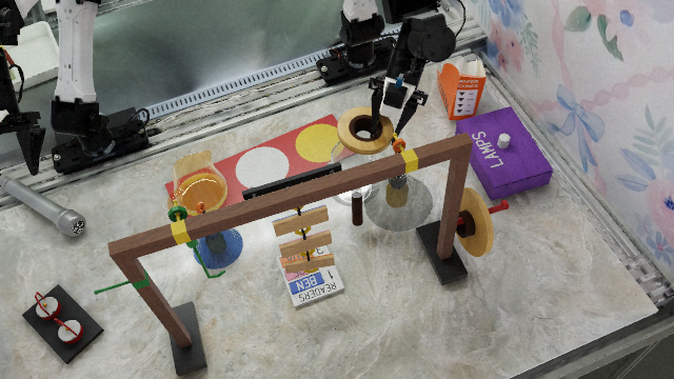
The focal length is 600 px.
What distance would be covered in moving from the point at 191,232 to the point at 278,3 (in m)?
0.959

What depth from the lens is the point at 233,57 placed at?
1.453 metres

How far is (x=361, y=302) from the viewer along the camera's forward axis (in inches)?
41.93

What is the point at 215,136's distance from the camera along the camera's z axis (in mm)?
1332

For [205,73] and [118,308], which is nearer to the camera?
[118,308]

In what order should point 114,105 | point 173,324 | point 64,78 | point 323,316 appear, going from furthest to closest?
point 114,105 > point 64,78 > point 323,316 > point 173,324

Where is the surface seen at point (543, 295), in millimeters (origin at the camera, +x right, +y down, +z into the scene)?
(364, 186, 1052)

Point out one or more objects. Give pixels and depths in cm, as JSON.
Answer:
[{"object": "lid", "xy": [513, 150], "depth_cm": 118.1}, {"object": "ben slip", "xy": [315, 279], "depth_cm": 109.0}, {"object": "clear dripper", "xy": [395, 205], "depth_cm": 91.6}]

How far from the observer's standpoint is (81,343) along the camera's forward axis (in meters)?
1.043

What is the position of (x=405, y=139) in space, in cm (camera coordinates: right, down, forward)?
(14.7, -10.7, 127.5)

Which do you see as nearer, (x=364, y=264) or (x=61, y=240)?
(x=364, y=264)

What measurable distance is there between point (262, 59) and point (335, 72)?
0.193 m

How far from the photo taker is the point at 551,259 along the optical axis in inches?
42.96

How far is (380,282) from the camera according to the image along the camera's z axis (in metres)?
1.085

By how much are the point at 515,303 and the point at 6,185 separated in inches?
40.60

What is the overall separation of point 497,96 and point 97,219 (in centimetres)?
90.2

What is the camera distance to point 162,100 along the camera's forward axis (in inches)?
54.47

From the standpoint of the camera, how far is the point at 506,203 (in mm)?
1009
